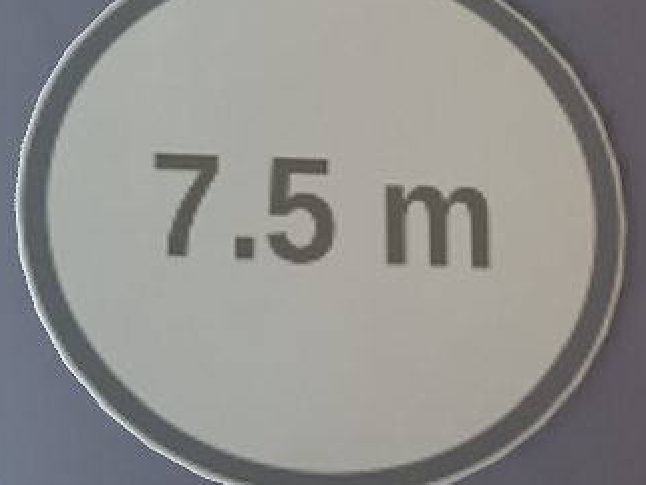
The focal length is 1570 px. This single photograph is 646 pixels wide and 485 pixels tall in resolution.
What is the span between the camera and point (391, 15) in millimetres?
114

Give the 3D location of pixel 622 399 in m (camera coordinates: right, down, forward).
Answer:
(0.021, 0.011, 0.110)

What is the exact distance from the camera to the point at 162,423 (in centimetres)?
11.1

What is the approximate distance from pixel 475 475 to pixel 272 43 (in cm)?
3.4

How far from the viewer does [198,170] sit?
113 mm

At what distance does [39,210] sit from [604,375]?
0.04 meters

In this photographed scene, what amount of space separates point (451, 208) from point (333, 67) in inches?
0.53

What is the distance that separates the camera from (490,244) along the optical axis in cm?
11.1

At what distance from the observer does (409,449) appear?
110 mm

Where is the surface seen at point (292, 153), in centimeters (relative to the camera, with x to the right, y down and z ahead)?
(-0.2, -0.6, 11.3)

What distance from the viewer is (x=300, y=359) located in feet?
0.36

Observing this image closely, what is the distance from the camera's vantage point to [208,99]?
0.373ft

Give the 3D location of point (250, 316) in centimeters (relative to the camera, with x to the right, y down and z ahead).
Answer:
(-0.5, 0.5, 11.2)

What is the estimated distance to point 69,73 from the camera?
0.11 metres

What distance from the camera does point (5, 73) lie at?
0.12 meters
